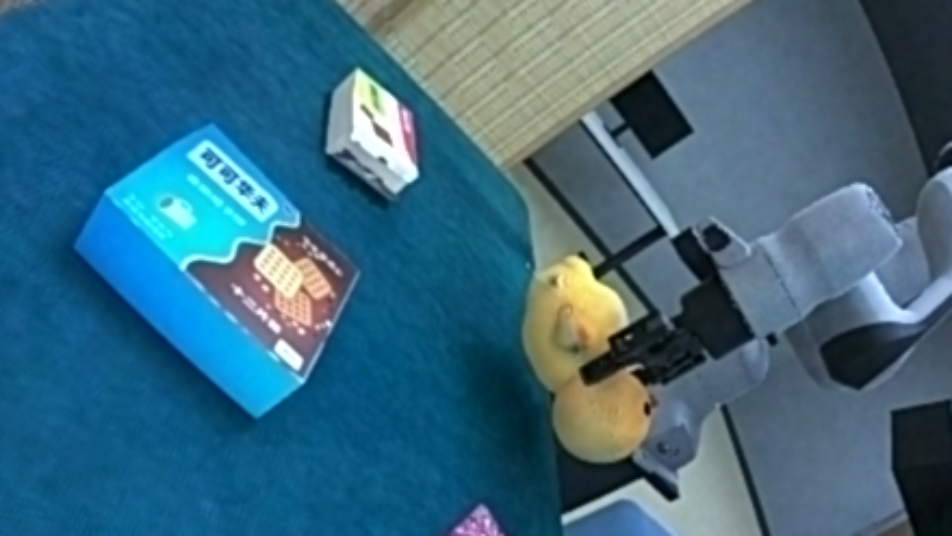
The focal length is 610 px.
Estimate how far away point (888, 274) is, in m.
0.725
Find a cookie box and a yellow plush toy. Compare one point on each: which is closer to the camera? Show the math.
Cookie box: pixel (202, 261), depth ~ 33.6 cm
Yellow plush toy: pixel (562, 311), depth ~ 58.0 cm
Compare the depths: 33.6 < 58.0
Answer: cookie box
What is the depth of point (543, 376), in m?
0.629
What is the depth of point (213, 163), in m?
0.388
